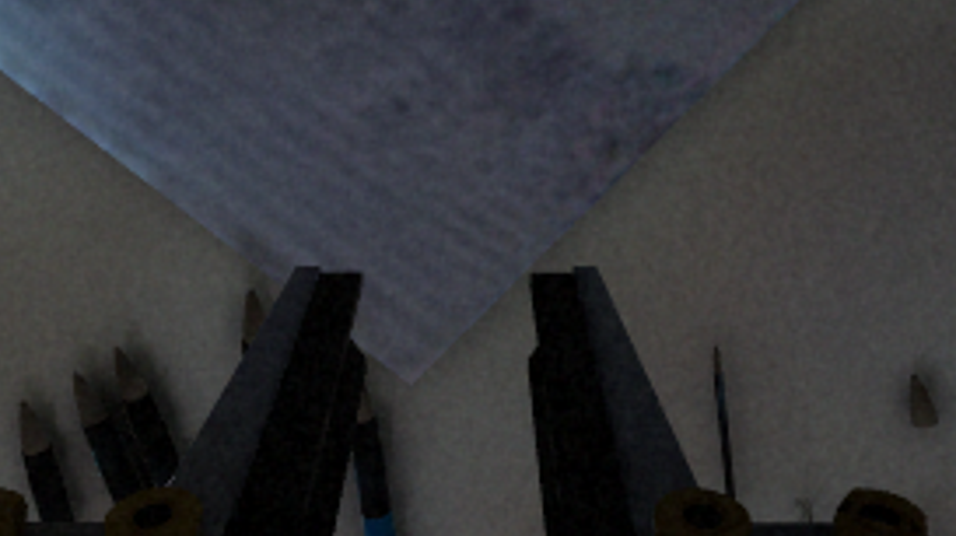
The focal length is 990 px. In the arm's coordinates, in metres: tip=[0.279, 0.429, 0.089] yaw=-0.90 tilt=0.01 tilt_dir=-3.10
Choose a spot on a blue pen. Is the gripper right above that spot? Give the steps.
Blue pen: pixel (372, 474)
Going straight down, the gripper lands at: (460, 132)
Offset right in the picture ≈ -0.030 m
Offset up in the picture ≈ -0.114 m
Picture right, in the arm's axes = (cos(yaw), sin(yaw)) = (cos(-0.90), sin(-0.90)) = (0.622, -0.783)
Picture up, in the arm's axes = (-sin(yaw), cos(yaw)) = (0.783, 0.622)
Move = offset right × picture right + offset up × picture up = -0.030 × (0.622, -0.783) + (-0.114) × (0.783, 0.622) = (-0.108, -0.047) m
Goal = tip + move = (0.279, 0.429) + (-0.108, -0.047) = (0.171, 0.382) m
Length of the move = √((-0.108)² + (-0.047)²) = 0.118 m
Lined up (within 0.02 m)? 0.118 ≥ 0.02, so no
